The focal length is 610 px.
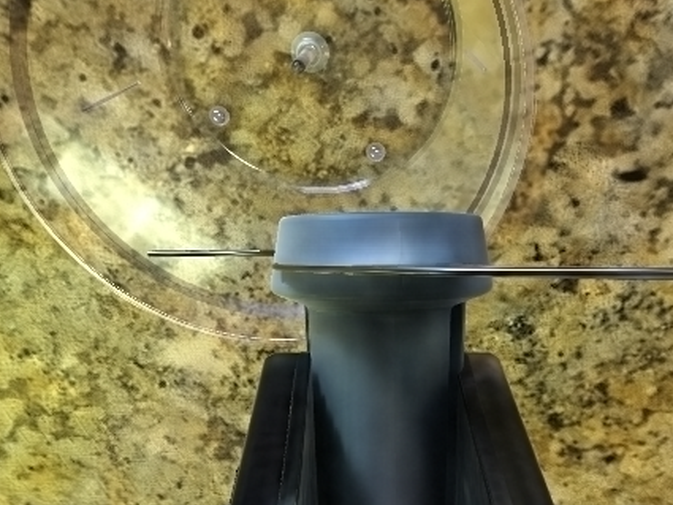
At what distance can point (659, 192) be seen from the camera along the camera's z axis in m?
0.253

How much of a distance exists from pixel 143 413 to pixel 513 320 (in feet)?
0.679

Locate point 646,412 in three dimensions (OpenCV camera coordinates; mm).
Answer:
(160, 83, 306)

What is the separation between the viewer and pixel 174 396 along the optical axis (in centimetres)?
33.2

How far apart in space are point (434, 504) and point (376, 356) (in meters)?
0.020

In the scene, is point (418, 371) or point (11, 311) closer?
point (418, 371)

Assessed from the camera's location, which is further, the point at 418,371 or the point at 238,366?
the point at 238,366

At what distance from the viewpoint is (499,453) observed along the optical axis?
61 mm

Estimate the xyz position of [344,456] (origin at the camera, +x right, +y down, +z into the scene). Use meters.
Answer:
(0.001, 0.024, 0.072)

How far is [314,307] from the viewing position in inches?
2.92

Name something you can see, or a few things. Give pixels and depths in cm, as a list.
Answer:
- food processor blade (390, 301): 6.6 cm

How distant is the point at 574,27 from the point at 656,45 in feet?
0.106

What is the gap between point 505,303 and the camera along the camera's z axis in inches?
11.23

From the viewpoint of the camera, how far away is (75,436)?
35.3 centimetres

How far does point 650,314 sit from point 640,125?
0.093 metres

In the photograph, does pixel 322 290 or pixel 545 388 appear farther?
pixel 545 388

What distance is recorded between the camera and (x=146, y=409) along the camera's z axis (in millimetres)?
339

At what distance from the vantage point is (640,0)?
0.221 m
